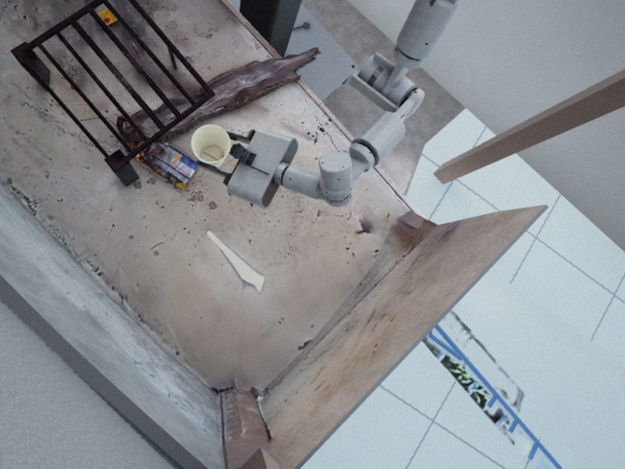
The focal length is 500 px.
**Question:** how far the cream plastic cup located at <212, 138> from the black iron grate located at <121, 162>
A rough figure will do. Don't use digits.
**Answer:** twenty-one centimetres

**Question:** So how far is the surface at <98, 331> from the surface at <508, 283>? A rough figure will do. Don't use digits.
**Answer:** one hundred ninety-nine centimetres

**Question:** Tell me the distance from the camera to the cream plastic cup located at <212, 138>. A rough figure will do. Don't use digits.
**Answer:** one hundred fourteen centimetres

